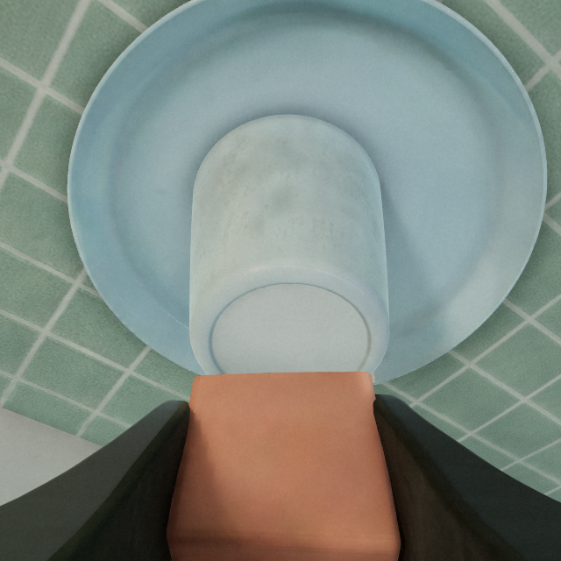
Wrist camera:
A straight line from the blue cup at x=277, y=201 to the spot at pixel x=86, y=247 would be 10 cm long.
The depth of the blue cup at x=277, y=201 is 15 cm.
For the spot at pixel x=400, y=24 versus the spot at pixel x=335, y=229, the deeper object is the spot at pixel x=400, y=24.
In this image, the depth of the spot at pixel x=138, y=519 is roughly 7 cm.
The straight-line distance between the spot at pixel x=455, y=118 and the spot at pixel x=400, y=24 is 4 cm.
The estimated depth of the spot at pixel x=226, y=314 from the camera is 14 cm.
